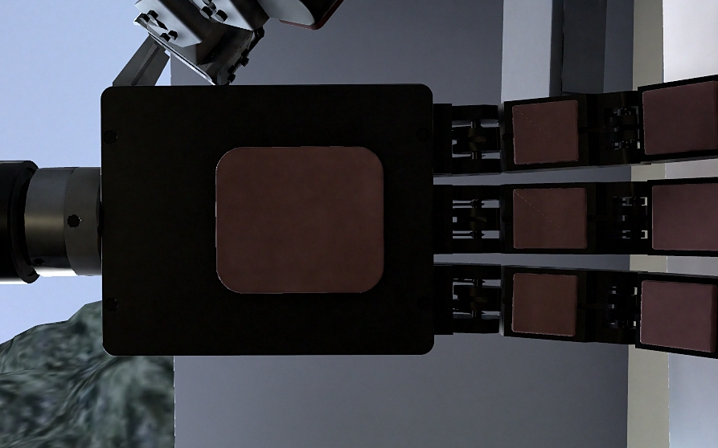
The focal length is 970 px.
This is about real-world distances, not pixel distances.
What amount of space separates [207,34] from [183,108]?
5.3cm

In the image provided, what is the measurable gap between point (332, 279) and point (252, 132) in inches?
2.59

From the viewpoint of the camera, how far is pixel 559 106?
1.241ft

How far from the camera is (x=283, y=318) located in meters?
0.381

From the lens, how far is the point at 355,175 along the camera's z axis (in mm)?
377

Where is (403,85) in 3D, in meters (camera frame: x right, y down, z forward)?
(0.017, -0.054, 0.381)

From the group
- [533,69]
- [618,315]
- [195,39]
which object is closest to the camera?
[195,39]

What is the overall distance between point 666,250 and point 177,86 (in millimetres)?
196

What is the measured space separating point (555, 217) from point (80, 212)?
0.186 metres

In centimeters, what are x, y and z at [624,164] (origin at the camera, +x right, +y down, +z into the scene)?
(10.2, -2.3, 37.4)

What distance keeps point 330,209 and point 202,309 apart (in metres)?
0.064

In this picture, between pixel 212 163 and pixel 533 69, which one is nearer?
pixel 212 163

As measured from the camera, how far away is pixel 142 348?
382 millimetres

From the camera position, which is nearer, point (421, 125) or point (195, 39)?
point (195, 39)

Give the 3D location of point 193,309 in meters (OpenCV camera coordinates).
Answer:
(-0.065, 0.034, 0.381)

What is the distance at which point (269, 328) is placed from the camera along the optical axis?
0.381 m

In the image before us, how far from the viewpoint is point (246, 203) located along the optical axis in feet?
1.240

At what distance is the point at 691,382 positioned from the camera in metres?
0.463

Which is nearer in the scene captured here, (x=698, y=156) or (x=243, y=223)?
(x=698, y=156)

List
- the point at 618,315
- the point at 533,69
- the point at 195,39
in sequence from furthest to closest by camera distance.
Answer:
the point at 533,69
the point at 618,315
the point at 195,39

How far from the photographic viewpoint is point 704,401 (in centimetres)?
45.1

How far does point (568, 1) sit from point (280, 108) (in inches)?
45.00

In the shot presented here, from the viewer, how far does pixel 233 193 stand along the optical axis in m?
0.378
